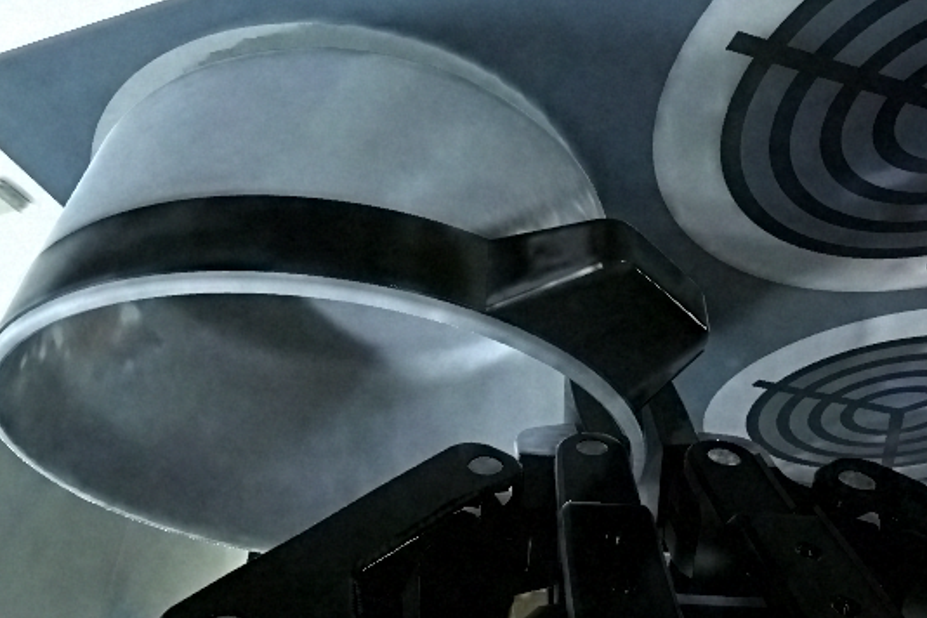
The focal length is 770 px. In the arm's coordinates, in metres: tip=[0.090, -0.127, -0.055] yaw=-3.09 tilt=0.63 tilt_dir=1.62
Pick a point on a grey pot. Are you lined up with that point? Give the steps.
Grey pot: pixel (169, 384)
Where the gripper would land if it went straight down: (603, 316)
Offset right in the picture ≈ -0.108 m
Offset up in the picture ≈ -0.021 m
Picture right, in the arm's axes = (cos(yaw), sin(yaw)) = (cos(-3.09), sin(-3.09)) = (-0.999, -0.052)
Picture up, in the arm's axes = (-sin(yaw), cos(yaw)) = (0.052, -0.999)
Move = offset right * picture right + offset up * picture up = -0.108 * (-0.999, -0.052) + (-0.021) * (0.052, -0.999) = (0.107, 0.027) m
New position = tip + move = (0.090, -0.127) + (0.107, 0.027) = (0.197, -0.100) m
Distance to move = sqrt(0.107^2 + 0.027^2) = 0.110 m
Lined up (within 0.02 m)? 0.110 >= 0.02, so no
